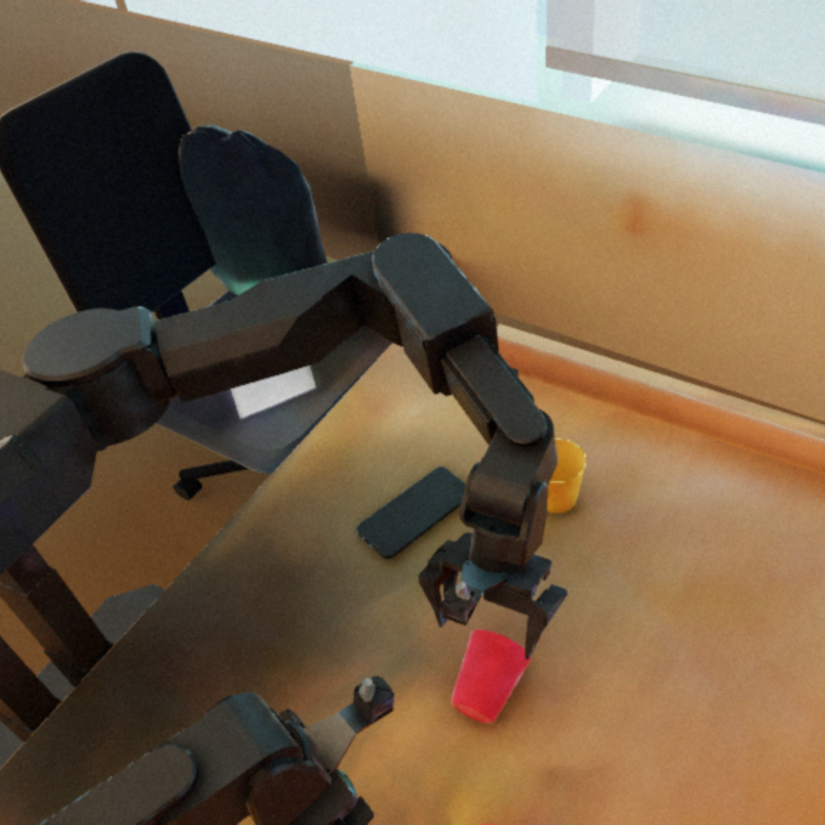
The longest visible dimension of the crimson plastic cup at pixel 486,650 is 10.0 cm.
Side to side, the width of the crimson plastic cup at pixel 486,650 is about 6.2 cm.
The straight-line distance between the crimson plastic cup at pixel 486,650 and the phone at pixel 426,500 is 28.8 cm.
